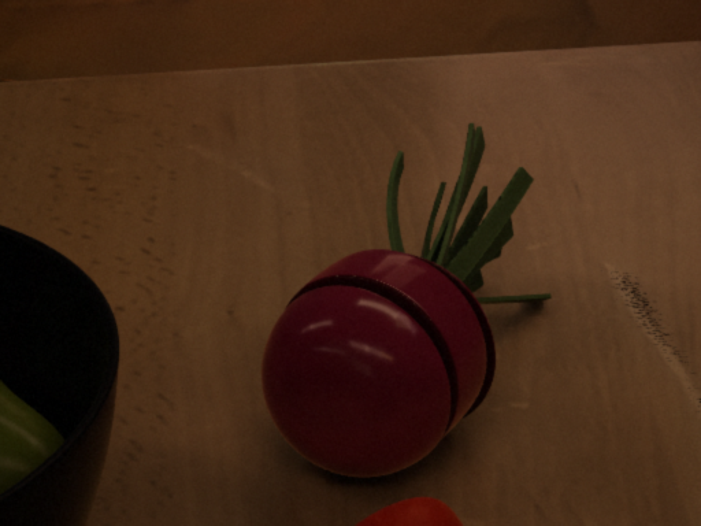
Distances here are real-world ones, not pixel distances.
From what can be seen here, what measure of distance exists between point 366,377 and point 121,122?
0.25 m

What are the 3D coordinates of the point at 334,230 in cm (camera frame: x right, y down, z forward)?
(-0.5, -1.0, 72.8)

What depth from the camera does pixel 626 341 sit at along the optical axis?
0.66 m

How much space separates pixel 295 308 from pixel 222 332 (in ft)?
0.28

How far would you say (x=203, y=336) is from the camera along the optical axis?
2.212ft

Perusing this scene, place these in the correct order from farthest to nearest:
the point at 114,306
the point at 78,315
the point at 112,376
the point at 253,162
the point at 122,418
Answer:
1. the point at 253,162
2. the point at 114,306
3. the point at 122,418
4. the point at 78,315
5. the point at 112,376

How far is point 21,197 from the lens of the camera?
756 millimetres

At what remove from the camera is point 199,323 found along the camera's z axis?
0.68 m

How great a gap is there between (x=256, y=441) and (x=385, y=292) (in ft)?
0.20

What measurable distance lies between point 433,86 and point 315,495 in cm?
25.1

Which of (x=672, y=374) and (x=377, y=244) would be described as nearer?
(x=672, y=374)

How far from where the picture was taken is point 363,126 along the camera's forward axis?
0.79 meters

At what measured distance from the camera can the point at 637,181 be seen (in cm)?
74.9

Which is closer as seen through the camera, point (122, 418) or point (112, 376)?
point (112, 376)

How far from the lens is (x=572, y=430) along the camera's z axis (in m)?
0.62

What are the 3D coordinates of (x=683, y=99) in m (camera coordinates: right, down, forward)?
(0.112, -0.055, 0.802)

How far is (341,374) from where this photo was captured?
58.1 cm

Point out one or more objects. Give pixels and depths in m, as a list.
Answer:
- red onion [463,266]: 0.648 m
